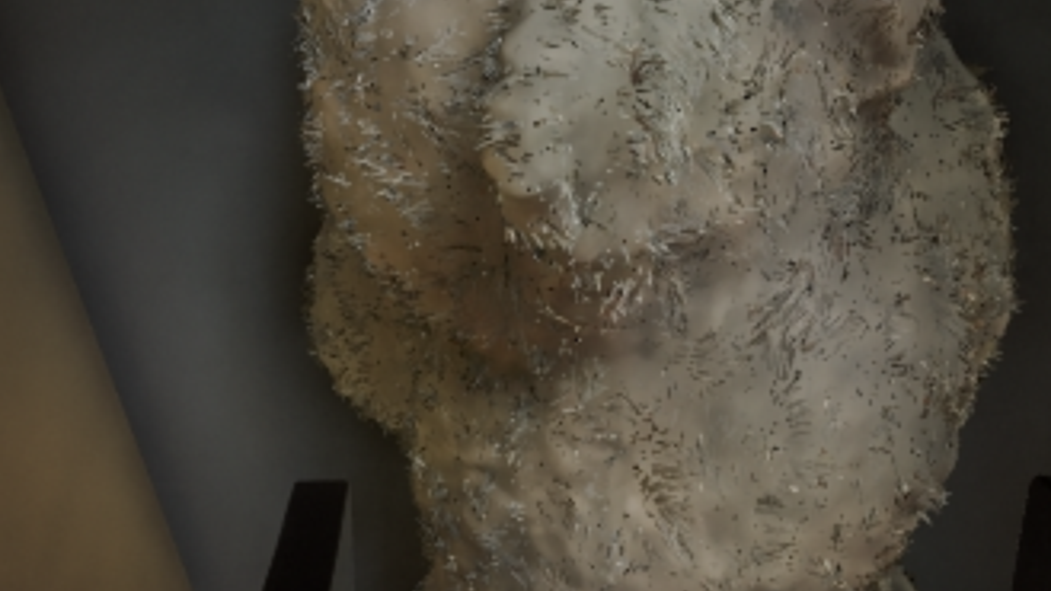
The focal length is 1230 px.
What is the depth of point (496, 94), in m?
0.11
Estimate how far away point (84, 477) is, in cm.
18.9
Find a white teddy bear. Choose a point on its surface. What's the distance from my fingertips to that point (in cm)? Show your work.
Where the fingertips would meet: at (665, 504), depth: about 17.0 cm
White teddy bear: at (761, 247), depth: about 13.7 cm
Ahead = object depth - fingertip depth = 13.7 - 17.0 = -3.3 cm
Right of the fingertips: about 0.4 cm
Down from the fingertips: about -3.3 cm
Total distance = sqrt(ahead^2 + right^2 + down^2) = sqrt((-3.3)^2 + 0.4^2 + (-3.3)^2) = 4.7 cm
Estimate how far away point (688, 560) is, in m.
0.14
